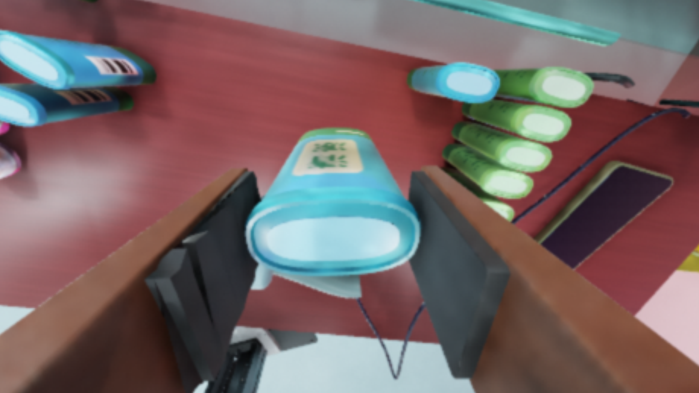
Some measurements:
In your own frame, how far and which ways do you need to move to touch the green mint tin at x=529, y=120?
It needs 0.131 m to the right, 0.008 m up and 0.100 m forward.
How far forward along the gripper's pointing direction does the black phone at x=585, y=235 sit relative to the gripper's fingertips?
Looks like 0.168 m.
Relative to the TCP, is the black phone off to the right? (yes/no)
yes
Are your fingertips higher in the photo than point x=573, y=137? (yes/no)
No.
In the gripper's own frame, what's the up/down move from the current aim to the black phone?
Offset is 0.142 m down.
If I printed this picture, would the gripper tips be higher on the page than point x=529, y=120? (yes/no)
No.
